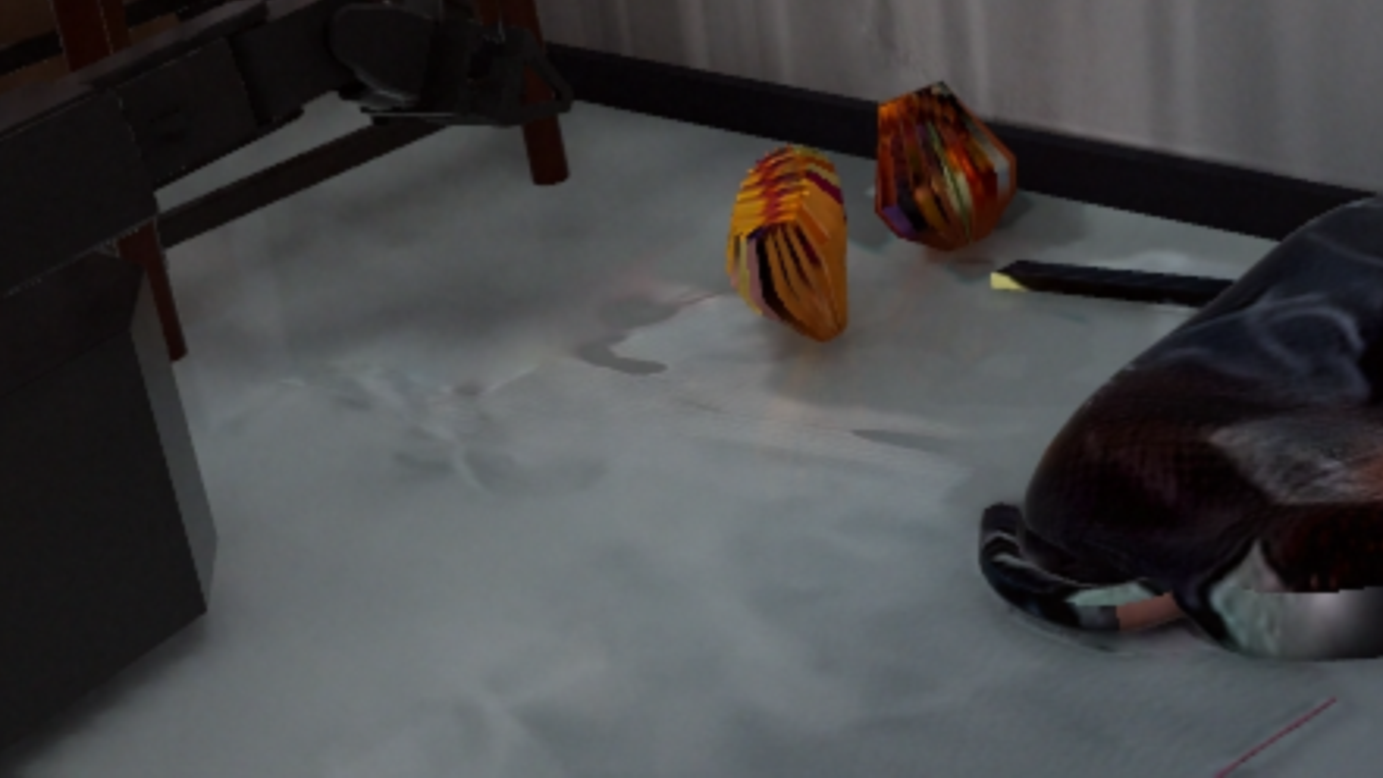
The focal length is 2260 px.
[request] Of the black backpack at (1346, 475) and the small paper lotus at (961, 205), which lies nearer to the camera?
[reply] The black backpack, it seems.
[request] Does the small paper lotus at (961, 205) fit in 0.2 metres of space side to side?
[reply] yes
[request] More than 0.06 metres wide: is that true of the pleated paper ornament at (804, 202)?
[reply] yes
[request] Please tell me the depth of the pleated paper ornament at (804, 202) as seen from the camera.
[reply] It's about 1.65 metres away.
